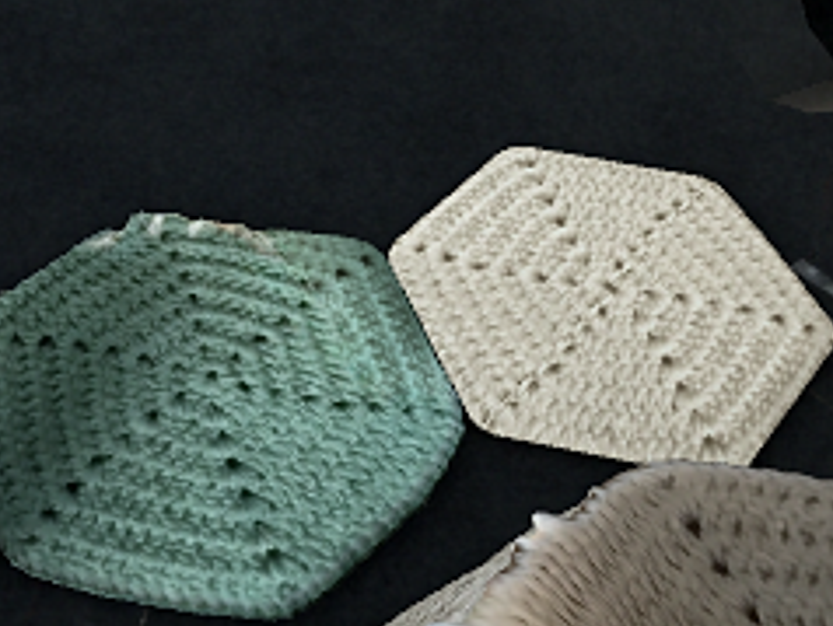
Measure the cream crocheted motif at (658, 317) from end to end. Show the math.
Actual size ≈ 16.5 cm
Endpoints: (396, 270), (832, 349)
Apparent size = √((832 - 396)² + (349 - 270)²) = 443 px
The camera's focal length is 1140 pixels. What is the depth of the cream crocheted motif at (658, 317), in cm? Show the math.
Depth = focal length · actual size / apparent size = 1140 · 16.5 / 443 = 42.5 cm
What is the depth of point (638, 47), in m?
0.552
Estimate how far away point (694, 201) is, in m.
0.474
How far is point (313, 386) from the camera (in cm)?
39.9
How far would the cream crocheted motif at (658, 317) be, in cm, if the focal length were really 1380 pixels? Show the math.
Depth = focal length · actual size / apparent size = 1380 · 16.5 / 443 = 51.4 cm
